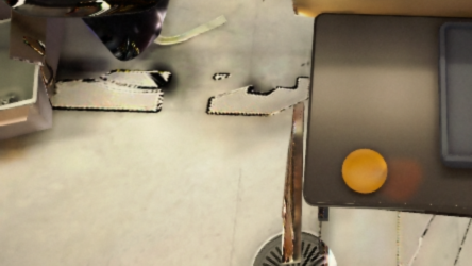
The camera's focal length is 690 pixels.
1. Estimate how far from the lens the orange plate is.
Approx. 122cm
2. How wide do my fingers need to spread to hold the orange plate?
Approx. 8cm
